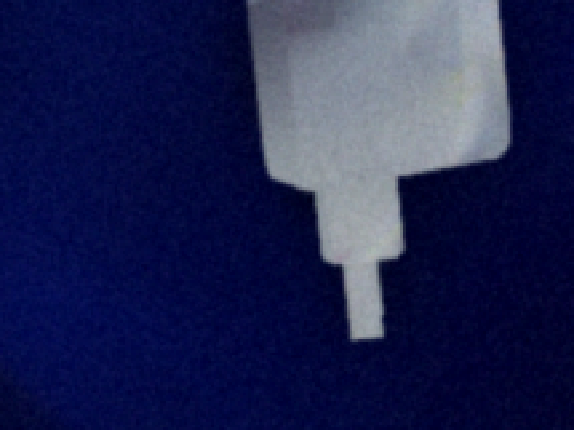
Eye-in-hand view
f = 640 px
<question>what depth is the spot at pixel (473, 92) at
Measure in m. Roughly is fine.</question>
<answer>0.11 m.</answer>
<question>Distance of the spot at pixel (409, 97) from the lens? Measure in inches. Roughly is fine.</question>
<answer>4 in.</answer>
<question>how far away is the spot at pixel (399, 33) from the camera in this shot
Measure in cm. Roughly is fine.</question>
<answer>11 cm.</answer>
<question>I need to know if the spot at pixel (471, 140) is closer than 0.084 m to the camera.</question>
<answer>No.</answer>
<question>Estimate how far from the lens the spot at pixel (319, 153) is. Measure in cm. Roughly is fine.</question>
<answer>12 cm.</answer>
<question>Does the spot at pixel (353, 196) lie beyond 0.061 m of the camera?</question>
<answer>Yes.</answer>
